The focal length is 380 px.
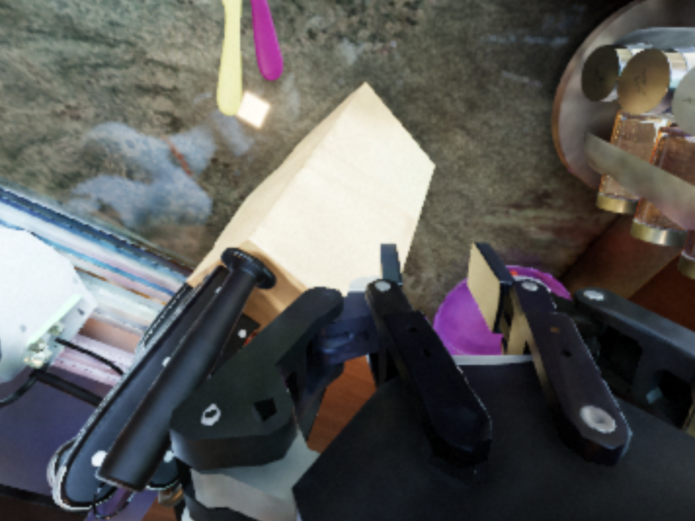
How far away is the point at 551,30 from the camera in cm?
33.1

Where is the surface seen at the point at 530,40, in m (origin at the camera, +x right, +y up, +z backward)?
(0.176, 0.212, -0.336)

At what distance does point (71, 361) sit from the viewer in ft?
1.997

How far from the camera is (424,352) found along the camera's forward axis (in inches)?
3.44

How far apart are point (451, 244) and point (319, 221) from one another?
0.844 feet

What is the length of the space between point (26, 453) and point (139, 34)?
2.702 ft

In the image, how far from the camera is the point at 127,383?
0.193 metres

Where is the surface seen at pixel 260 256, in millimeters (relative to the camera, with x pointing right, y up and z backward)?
(-48, 3, -222)

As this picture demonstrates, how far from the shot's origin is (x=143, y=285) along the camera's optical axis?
1.702ft

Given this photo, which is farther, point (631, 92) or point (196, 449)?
point (631, 92)

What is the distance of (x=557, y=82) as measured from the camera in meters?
0.355

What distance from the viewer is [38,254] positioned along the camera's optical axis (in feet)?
1.559

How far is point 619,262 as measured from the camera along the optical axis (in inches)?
18.33

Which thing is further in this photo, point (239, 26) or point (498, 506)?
point (239, 26)

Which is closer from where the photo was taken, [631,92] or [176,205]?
[631,92]

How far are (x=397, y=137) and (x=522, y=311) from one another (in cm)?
28.1

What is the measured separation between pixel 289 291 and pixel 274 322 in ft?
0.440

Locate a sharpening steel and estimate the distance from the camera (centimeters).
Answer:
[122,469], 15.7 centimeters
